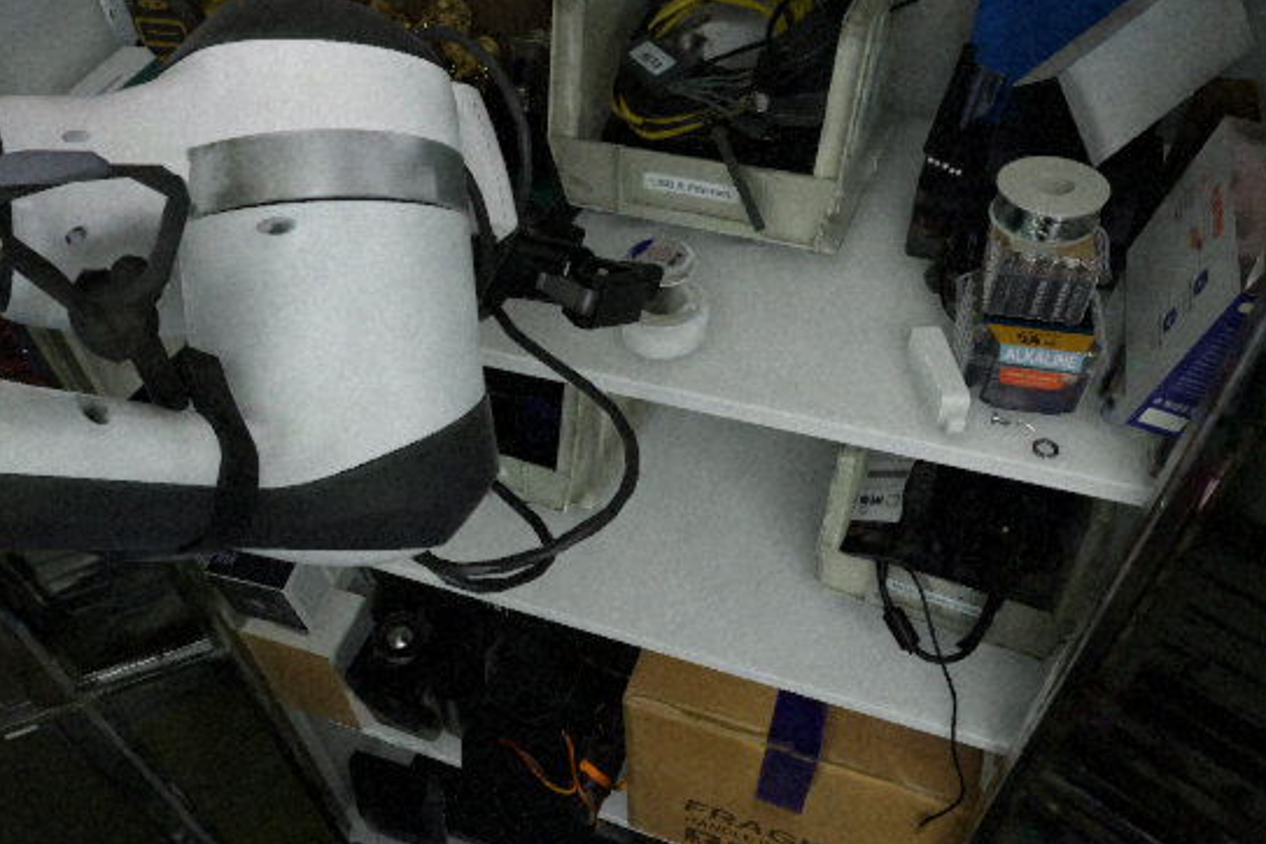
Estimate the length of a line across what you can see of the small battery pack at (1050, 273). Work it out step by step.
True span ≈ 7.1 cm
Endpoints: (981, 272), (1109, 275)
Span in the image = √((1109 − 981)² + (275 − 272)²) = 128 px
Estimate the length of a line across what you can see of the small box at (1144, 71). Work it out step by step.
True span ≈ 7.2 cm
Endpoints: (1105, 17), (1172, 109)
Span in the image = √((1172 − 1105)² + (109 − 17)²) = 114 px
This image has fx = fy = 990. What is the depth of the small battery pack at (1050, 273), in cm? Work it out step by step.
Depth = focal length × true span ÷ span in the image = 990 × 7.1 ÷ 128 = 54.9 cm
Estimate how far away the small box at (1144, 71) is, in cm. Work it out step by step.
Depth = focal length × true span ÷ span in the image = 990 × 7.2 ÷ 114 = 62.5 cm
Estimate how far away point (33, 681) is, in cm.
111.4
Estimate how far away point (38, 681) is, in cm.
111.7
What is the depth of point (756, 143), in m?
0.695
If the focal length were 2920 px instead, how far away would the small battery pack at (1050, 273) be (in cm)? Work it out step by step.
Depth = focal length × true span ÷ span in the image = 2920 × 7.1 ÷ 128 = 162.0 cm
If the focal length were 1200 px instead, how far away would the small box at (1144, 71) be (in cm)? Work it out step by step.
Depth = focal length × true span ÷ span in the image = 1200 × 7.2 ÷ 114 = 75.8 cm
